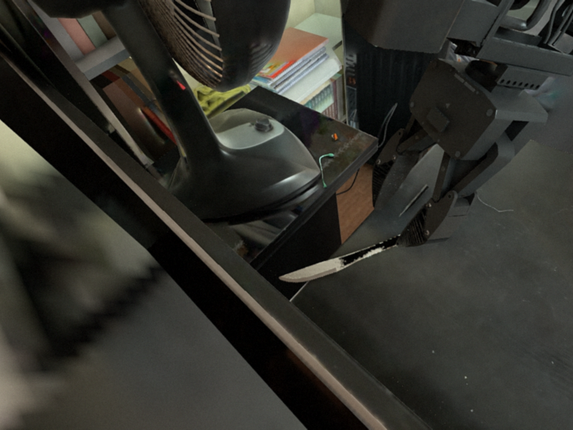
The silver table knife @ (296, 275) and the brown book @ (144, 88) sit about 73.6 centimetres from each other.
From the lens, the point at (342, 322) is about 34.2 centimetres away.
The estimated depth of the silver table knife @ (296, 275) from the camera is 38.2 centimetres.
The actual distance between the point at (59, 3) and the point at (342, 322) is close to 46.0 centimetres.
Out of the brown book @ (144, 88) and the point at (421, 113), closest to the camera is the point at (421, 113).
